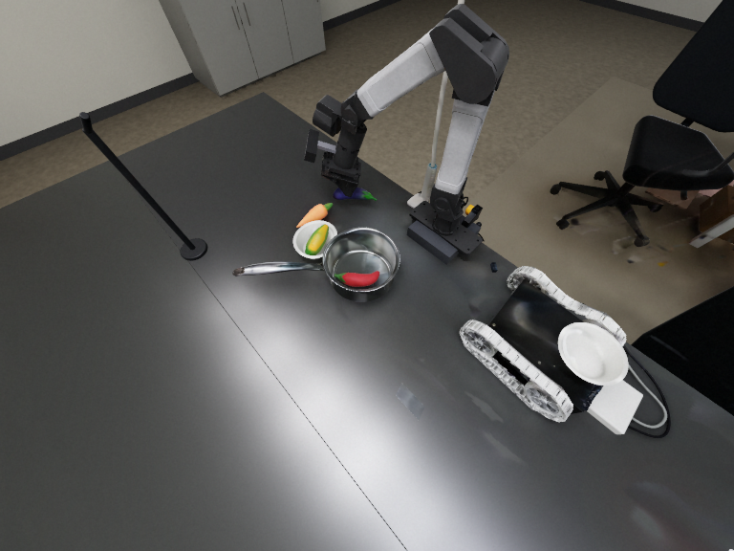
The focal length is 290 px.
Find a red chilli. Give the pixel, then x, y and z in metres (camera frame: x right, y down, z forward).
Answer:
(346, 276), at (-0.051, 0.004, 0.708)

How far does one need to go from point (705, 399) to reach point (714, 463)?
12.1 cm

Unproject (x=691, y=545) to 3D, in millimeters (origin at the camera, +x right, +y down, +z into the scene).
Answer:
(537, 447, 477)

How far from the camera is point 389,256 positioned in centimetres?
74.4

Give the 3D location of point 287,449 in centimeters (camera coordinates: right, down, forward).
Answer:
(-15.3, 33.2, 55.1)

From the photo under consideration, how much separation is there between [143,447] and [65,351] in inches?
12.34

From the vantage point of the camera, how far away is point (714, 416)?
57.3 cm

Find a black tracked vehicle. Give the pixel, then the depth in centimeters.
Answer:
(539, 325), 60.4 centimeters

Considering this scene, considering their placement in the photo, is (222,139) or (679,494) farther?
(222,139)

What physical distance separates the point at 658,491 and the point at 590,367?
228mm

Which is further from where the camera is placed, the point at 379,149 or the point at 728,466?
the point at 379,149

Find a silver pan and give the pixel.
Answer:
[375, 243]

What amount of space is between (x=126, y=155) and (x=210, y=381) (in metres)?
0.904

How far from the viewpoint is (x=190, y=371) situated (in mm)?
627

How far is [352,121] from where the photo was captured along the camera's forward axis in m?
0.605

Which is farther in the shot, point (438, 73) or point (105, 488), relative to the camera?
point (105, 488)

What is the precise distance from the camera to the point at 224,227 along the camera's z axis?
83.4 centimetres

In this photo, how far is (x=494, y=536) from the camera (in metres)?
0.485

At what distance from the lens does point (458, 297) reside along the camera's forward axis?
712 millimetres

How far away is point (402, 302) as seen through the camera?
706 mm
